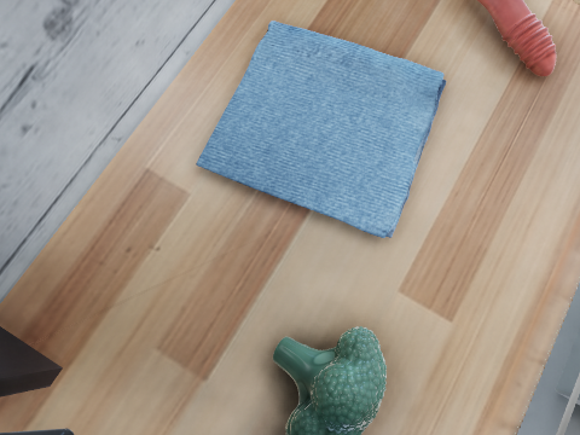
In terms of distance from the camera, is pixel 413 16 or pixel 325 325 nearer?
pixel 325 325

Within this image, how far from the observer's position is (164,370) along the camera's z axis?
19.1cm

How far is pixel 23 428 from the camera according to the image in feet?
0.62

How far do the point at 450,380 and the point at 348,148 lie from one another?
0.13m

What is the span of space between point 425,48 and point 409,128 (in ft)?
0.18

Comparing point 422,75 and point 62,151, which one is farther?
point 422,75

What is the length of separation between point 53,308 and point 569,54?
0.32 m

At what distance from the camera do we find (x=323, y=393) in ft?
0.50

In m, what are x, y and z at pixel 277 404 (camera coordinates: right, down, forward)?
(-0.006, 0.088, 0.183)

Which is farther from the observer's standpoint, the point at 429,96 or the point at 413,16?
the point at 413,16

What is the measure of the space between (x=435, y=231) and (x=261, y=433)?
0.13 m

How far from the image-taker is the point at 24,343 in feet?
0.65

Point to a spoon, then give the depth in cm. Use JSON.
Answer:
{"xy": [505, 16], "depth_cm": 20.4}

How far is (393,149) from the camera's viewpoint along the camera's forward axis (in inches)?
7.96

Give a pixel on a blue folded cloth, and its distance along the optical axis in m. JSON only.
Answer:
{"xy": [341, 105], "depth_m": 0.210}

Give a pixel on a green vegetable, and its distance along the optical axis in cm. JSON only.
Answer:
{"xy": [330, 375], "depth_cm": 15.5}

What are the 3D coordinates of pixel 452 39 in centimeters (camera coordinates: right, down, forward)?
(9.7, -10.6, 22.1)

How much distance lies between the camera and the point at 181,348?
192 mm

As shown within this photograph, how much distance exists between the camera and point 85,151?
199mm

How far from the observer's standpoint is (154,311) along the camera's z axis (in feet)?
0.65
